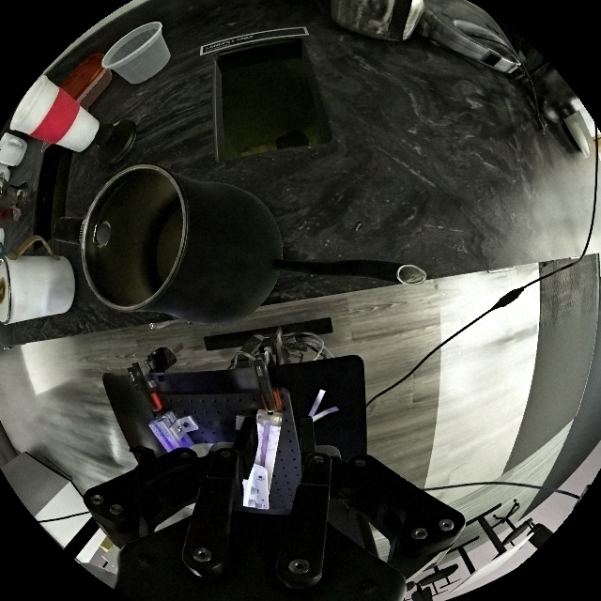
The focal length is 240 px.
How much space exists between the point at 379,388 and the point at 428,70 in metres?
1.300

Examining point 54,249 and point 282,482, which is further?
point 282,482

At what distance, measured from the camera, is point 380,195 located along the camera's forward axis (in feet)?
0.800

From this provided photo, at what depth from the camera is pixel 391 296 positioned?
44.06 inches

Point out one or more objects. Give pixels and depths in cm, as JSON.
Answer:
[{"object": "black kettle", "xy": [194, 266], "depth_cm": 11.3}, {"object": "white cup", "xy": [87, 136], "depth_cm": 21.1}, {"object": "white mug", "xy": [51, 294], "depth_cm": 20.3}]

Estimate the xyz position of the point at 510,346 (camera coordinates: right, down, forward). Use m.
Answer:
(1.437, 0.312, 1.153)

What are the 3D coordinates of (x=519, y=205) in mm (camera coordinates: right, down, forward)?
(349, -152, 240)

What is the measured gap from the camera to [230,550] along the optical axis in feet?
0.128

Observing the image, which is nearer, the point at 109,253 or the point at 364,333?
the point at 109,253

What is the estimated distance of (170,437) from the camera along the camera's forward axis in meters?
0.353

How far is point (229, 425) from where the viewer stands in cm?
39.6

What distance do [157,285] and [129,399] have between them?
0.398m

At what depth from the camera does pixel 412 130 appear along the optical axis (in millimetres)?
233

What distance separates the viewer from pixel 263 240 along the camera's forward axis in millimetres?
186

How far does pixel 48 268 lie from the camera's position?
198 millimetres

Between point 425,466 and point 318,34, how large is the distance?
2.125m

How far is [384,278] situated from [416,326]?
3.856 feet

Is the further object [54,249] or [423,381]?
[423,381]
